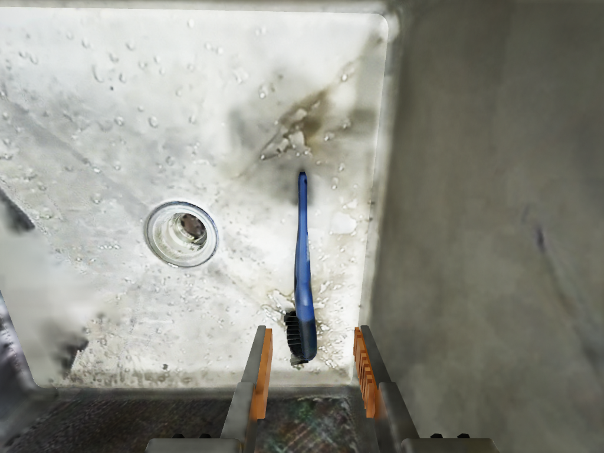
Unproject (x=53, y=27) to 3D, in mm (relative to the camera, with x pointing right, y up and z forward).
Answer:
(-238, 191, 303)

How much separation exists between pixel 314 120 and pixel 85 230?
0.305 m

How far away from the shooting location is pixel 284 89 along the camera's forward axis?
33.0cm

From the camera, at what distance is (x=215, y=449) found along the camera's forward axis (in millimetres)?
88

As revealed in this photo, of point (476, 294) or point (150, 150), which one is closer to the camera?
point (476, 294)

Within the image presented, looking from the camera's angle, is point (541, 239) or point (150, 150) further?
point (150, 150)

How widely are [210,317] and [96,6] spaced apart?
0.364 metres

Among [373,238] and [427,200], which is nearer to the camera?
[427,200]

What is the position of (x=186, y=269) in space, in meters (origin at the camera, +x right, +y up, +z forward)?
(-0.150, -0.056, 0.411)

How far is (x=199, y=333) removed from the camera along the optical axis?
0.439m

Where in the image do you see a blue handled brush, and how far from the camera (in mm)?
(296, 321), 409 mm

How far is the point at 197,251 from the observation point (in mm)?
410

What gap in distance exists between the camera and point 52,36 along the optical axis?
306mm

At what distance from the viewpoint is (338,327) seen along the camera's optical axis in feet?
1.426

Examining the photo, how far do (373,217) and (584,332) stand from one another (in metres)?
0.264

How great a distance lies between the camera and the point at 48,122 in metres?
0.339

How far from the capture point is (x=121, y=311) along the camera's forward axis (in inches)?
16.75

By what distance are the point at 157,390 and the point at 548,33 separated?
0.558 metres
